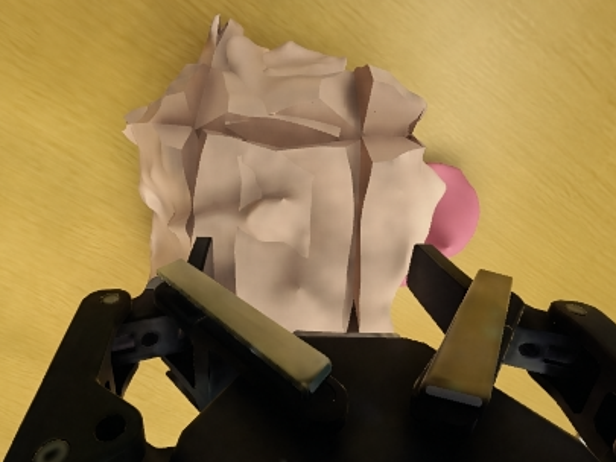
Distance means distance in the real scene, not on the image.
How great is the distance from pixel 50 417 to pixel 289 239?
10.3 cm

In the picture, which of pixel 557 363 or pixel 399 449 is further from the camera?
pixel 557 363

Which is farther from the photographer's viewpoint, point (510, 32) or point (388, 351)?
point (510, 32)

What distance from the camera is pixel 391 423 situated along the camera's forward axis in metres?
0.079

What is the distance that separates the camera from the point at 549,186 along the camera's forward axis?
12.15 inches

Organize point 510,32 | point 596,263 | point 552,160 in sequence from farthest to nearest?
point 596,263 > point 552,160 > point 510,32

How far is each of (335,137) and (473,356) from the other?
0.363 feet

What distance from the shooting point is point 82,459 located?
0.059 m

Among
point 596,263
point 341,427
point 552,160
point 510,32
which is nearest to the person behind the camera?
point 341,427

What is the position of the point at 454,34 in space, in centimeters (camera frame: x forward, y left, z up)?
(25.0, -9.2, 13.1)

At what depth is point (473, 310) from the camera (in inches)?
4.05

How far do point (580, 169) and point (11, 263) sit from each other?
0.457 m

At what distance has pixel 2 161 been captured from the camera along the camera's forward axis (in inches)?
9.20

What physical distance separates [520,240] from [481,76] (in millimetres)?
140

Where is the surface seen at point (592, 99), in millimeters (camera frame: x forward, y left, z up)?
(284, -194, 94)

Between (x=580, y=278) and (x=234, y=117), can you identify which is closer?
(x=234, y=117)

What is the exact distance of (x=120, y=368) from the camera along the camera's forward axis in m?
0.106

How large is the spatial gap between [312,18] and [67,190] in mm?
217

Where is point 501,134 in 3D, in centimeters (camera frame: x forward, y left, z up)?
(28.5, -13.5, 7.2)

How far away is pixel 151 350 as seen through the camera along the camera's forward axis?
10.7 centimetres

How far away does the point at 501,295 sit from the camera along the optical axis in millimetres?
112

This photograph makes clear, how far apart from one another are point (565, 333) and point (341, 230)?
0.258ft

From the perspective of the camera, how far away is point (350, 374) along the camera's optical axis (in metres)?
0.090
